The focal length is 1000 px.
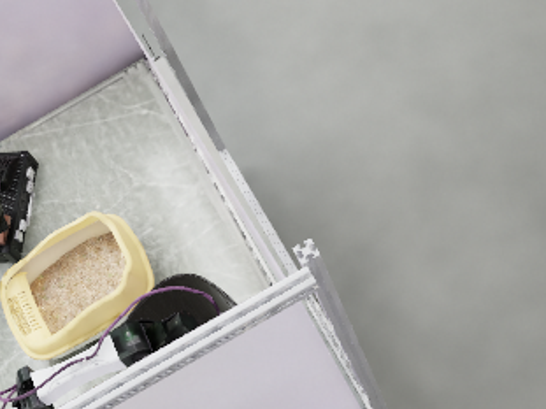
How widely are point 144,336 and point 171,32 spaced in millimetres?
2011

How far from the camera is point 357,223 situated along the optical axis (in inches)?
128.52

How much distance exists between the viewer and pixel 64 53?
2652 mm

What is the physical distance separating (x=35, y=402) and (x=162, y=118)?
95.6cm

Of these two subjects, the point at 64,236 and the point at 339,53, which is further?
the point at 339,53

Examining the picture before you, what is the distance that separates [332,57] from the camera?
3.577 meters

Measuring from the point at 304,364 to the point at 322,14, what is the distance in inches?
85.77

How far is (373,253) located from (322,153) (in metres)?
0.419

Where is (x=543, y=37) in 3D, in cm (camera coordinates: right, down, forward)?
(91.2, -56.1, 342.3)

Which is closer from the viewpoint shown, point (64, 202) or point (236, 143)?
point (64, 202)

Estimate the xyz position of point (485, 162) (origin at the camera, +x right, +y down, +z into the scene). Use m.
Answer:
(0.689, -0.136, 3.262)

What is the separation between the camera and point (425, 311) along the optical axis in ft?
10.102

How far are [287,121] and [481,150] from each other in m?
0.677

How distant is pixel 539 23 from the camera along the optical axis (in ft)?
11.319

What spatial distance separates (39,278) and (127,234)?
0.274m

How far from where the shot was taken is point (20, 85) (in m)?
2.664

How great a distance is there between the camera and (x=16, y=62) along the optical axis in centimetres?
259.5

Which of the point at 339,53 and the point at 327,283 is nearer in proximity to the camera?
the point at 327,283

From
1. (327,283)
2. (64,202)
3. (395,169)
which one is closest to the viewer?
(327,283)

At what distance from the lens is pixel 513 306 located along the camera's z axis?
3.026 metres

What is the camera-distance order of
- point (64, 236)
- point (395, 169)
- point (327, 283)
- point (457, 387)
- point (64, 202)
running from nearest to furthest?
point (327, 283) < point (64, 236) < point (64, 202) < point (457, 387) < point (395, 169)

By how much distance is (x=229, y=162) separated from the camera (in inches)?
128.17

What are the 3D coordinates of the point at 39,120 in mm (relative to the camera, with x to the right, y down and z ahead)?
(-640, -230, 2746)
